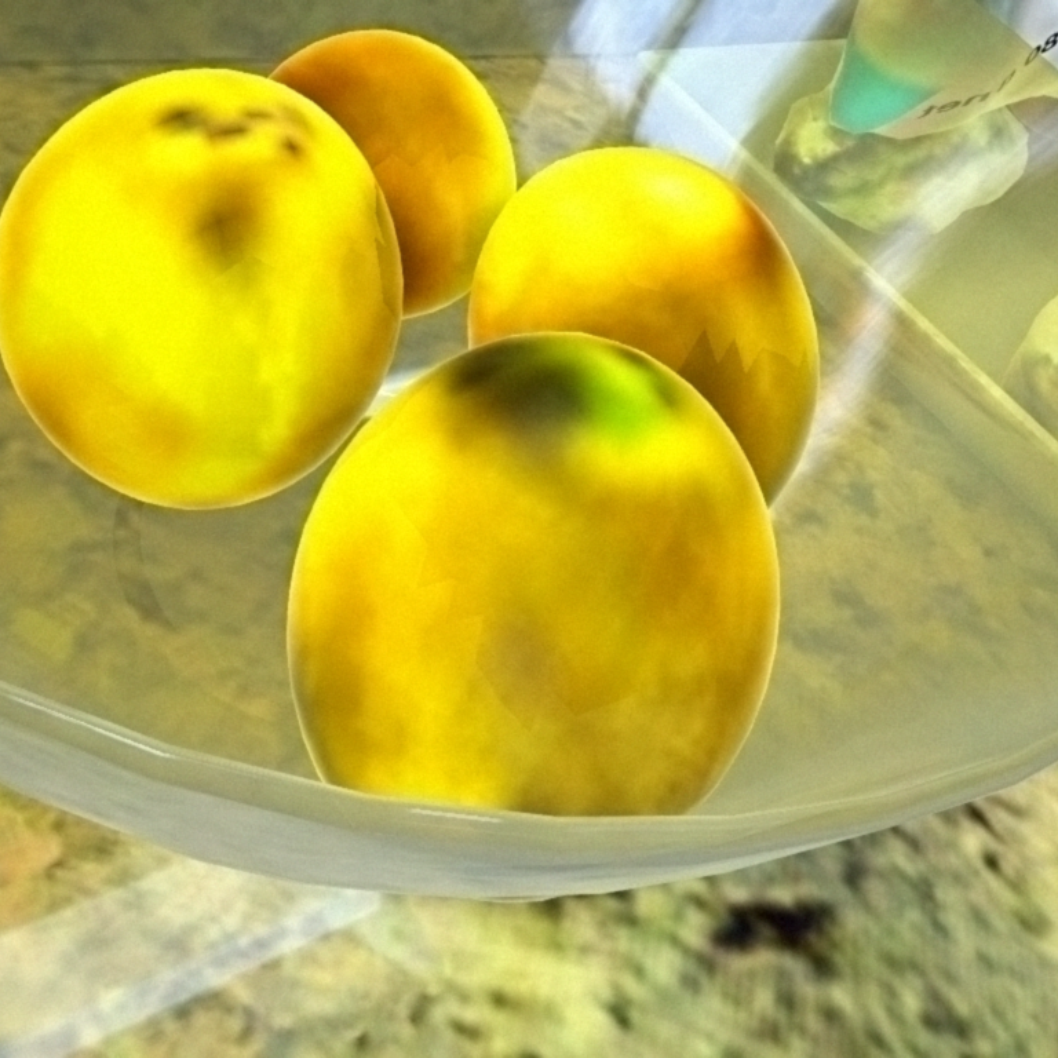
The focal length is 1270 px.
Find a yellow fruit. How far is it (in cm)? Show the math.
Location: (168, 270)
Edges: (102, 98), (294, 482)
Apparent size = √((294 − 102)² + (482 − 98)²) = 429 px
True size ≈ 6.7 cm
Distance = focal length × true size ÷ apparent size = 1270 × 6.7 ÷ 429 = 19.8 cm
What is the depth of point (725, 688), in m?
0.174
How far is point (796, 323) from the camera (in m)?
0.228
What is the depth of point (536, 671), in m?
0.164
